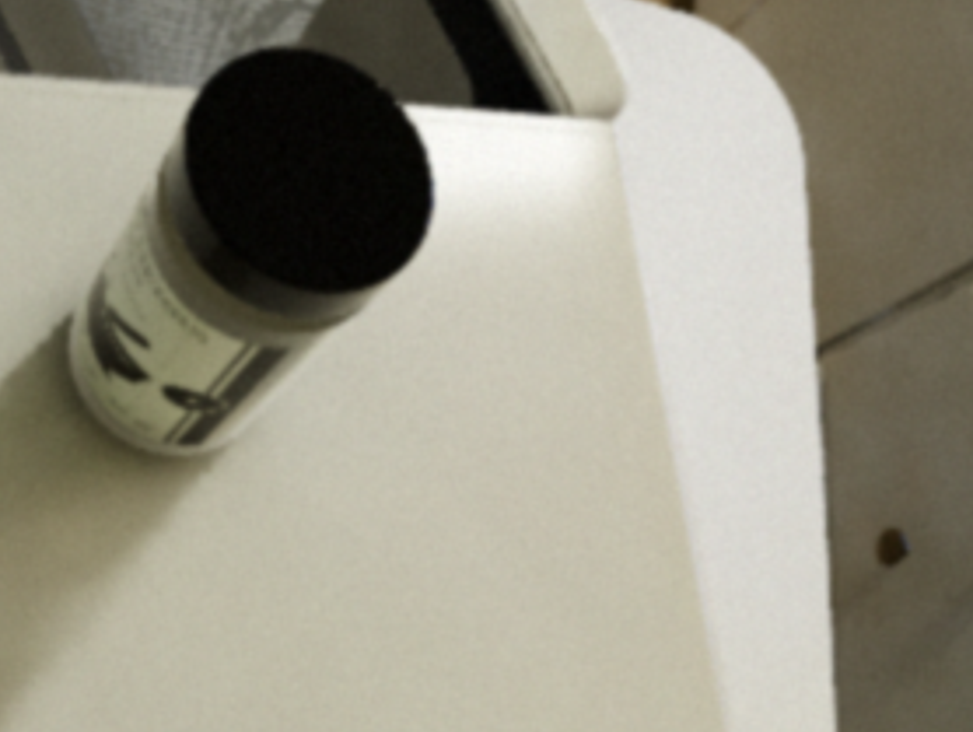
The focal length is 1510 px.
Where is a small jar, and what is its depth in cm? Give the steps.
Pixel: (169, 380)
Endpoints: (101, 265), (272, 396)
Size in pixels = √((272 − 101)² + (396 − 265)²) = 215 px
Actual size ≈ 4.1 cm
Distance = focal length × actual size / size in pixels = 1510 × 4.1 / 215 = 28.8 cm
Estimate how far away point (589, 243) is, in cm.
37.1
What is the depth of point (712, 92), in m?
0.81
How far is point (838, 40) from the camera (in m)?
1.48
